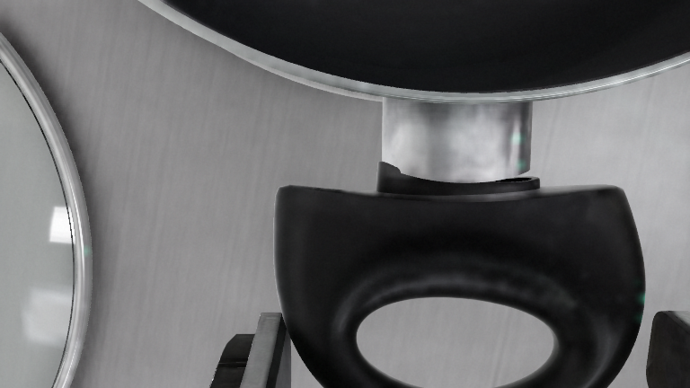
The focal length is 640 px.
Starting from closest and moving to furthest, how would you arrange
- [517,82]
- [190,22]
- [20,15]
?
1. [190,22]
2. [517,82]
3. [20,15]

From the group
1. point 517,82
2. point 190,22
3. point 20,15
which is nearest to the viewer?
point 190,22

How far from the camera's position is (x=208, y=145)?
0.768 ft

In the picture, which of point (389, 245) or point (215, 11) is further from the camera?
point (215, 11)

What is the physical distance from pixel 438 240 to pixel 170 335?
14.5cm

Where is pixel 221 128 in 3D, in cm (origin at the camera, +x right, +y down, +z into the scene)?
(-4.5, -2.4, 23.4)

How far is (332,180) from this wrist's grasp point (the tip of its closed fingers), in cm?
8.8

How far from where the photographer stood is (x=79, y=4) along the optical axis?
0.227 metres

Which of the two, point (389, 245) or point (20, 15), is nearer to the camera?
point (389, 245)

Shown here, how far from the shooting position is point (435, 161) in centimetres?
13.8

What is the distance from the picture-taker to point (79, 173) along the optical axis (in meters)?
0.234

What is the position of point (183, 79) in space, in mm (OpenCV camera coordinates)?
(-58, -41, 231)

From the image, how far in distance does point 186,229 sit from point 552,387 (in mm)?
149

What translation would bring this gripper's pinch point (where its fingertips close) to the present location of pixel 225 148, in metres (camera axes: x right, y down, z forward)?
(-0.073, -0.049, 0.069)

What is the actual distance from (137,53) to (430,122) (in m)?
0.135

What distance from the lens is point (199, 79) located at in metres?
0.231

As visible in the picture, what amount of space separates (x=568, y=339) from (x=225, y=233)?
0.457 ft

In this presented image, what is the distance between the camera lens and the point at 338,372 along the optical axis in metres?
0.130

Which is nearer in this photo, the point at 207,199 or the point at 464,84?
the point at 464,84

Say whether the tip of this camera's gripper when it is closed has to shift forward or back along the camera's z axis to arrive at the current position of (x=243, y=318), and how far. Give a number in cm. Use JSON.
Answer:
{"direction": "forward", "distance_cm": 7.6}

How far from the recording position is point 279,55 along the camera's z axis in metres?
0.209

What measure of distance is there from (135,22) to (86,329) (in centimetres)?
11.1

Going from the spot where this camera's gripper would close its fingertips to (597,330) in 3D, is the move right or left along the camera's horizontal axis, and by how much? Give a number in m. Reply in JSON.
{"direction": "right", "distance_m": 0.022}

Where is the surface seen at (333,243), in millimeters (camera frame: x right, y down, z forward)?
(-2, 10, 133)

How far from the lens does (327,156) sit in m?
0.236

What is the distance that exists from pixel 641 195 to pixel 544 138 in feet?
0.140

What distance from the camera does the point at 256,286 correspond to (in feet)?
0.789
